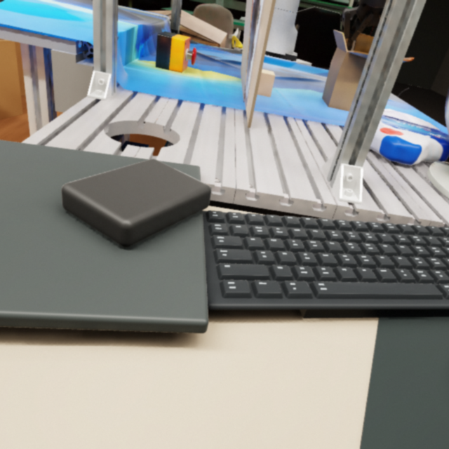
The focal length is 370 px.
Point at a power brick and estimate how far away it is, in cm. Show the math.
Location: (146, 197)
Edges: (81, 219), (206, 184)
Size in the image = sqrt((206 - 81)^2 + (219 - 184)^2) = 130 px
Real size ≈ 10.5 cm
Depth = focal length * real size / size in the image = 370 * 10.5 / 130 = 29.9 cm
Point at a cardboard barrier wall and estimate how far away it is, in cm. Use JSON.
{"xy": [260, 15], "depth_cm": 63.9}
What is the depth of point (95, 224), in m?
0.272
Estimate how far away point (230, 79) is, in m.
0.929
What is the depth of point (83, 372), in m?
0.210
